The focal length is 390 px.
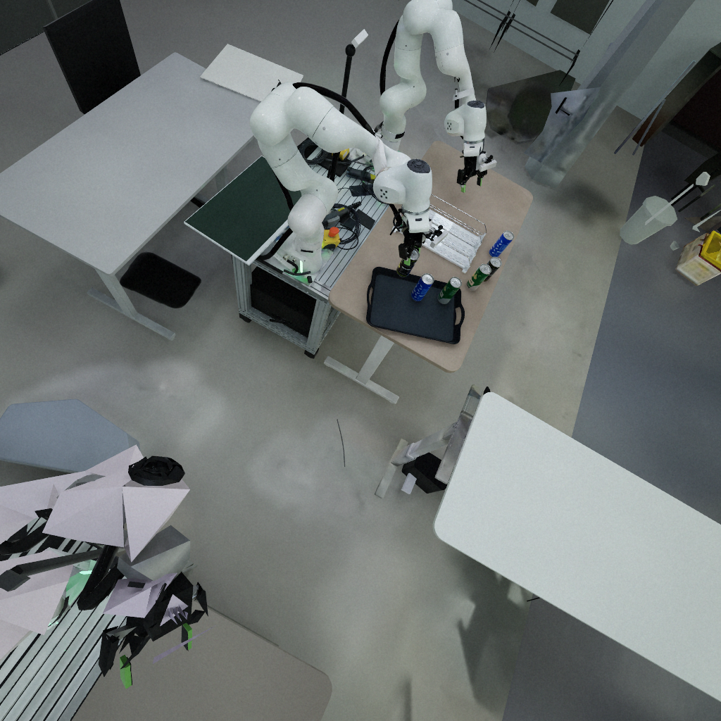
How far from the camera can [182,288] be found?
6.551 feet

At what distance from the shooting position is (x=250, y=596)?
1.902 m

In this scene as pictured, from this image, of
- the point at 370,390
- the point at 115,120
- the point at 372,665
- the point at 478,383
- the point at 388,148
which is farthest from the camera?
the point at 478,383

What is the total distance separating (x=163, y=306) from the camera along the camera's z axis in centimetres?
234.4

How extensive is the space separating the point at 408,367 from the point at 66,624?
6.459 feet

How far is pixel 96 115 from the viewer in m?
1.718

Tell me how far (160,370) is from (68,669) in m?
1.399

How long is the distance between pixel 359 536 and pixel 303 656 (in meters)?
0.585

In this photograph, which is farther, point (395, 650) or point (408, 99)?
point (395, 650)

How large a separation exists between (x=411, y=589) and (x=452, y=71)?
2407 mm

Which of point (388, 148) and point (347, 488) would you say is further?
point (347, 488)

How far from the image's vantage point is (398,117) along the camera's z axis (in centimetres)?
181.4

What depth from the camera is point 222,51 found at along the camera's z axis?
208.2 centimetres

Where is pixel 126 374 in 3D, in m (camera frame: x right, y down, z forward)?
(-1.281, 0.079, 2.154)

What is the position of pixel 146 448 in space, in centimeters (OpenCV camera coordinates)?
(-111.1, 45.8, 204.0)

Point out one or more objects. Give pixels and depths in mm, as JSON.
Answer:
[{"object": "white rectangular panel", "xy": [263, 79], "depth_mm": 2058}, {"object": "white can dispenser rack", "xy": [468, 244], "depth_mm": 1820}]

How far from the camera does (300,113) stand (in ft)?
3.627

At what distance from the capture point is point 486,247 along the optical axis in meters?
1.852
